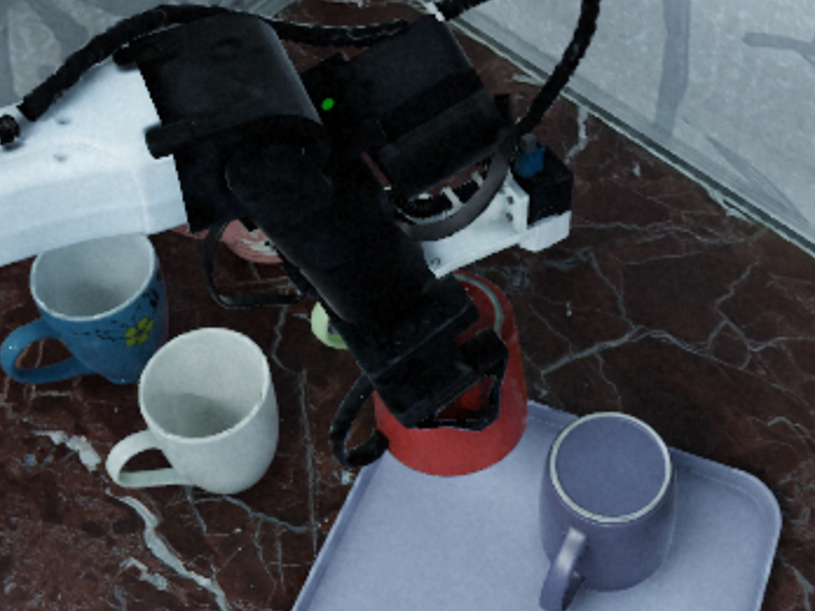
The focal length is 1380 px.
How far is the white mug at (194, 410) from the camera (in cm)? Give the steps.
Physical size ≈ 9.9 cm
Endpoints: (189, 484), (200, 330)
Apparent size = √((200 − 189)² + (484 − 330)²) = 154 px
Depth = focal length × physical size / apparent size = 1380 × 9.9 / 154 = 88.7 cm
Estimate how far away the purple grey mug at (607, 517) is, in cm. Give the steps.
Physical size ≈ 11.4 cm
Endpoints: (607, 412), (607, 592)
Apparent size = 592 − 412 = 180 px
Depth = focal length × physical size / apparent size = 1380 × 11.4 / 180 = 87.4 cm
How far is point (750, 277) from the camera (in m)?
1.02
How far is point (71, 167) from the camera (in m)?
0.55
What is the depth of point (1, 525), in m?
0.92
